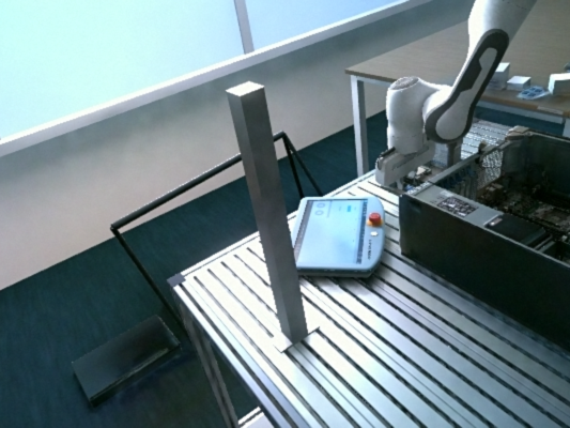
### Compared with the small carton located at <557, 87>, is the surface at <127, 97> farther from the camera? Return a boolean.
True

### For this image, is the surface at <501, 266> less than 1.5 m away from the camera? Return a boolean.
True

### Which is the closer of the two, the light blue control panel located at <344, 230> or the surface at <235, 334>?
The surface at <235, 334>, I think.

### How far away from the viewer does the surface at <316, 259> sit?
Close to 1.05 m.

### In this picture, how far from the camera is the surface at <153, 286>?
1.78 m.

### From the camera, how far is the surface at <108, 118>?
Looks like 2.58 m.

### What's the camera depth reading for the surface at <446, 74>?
2.23 m.

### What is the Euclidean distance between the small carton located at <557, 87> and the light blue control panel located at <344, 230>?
I'd say 1.28 m.

